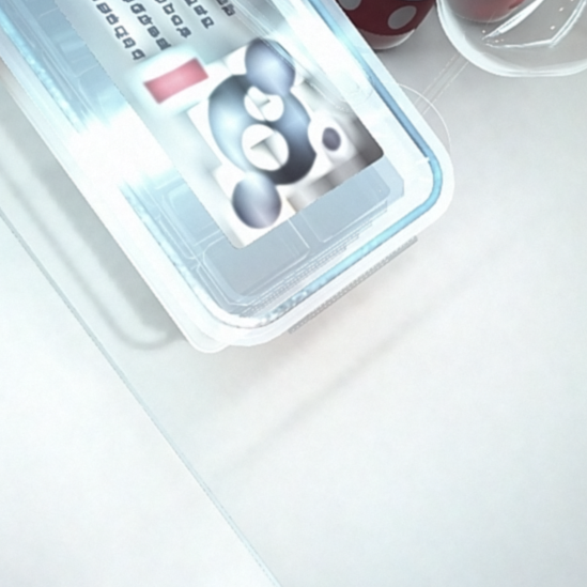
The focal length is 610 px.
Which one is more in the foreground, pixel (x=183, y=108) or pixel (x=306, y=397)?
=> pixel (x=183, y=108)
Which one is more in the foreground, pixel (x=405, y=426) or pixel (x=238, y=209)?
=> pixel (x=238, y=209)
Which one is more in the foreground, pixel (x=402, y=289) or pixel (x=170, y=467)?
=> pixel (x=170, y=467)
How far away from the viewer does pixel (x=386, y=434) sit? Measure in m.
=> 0.338
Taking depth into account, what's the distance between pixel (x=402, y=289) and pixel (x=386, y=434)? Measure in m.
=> 0.086
